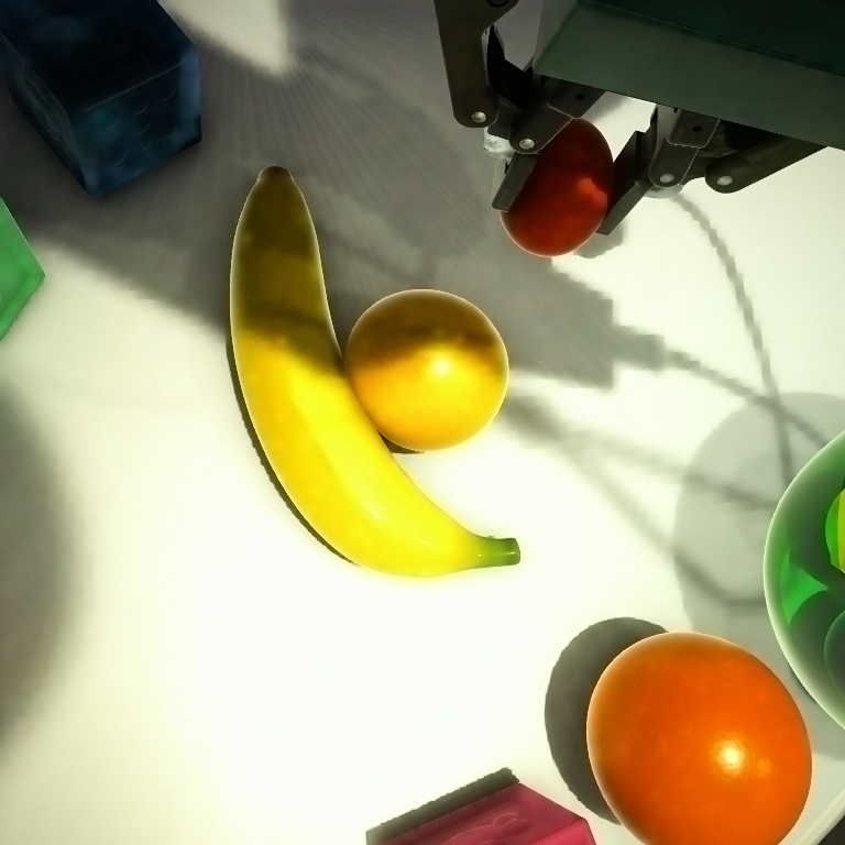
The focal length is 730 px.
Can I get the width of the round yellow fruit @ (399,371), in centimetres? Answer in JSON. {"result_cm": 5.6}
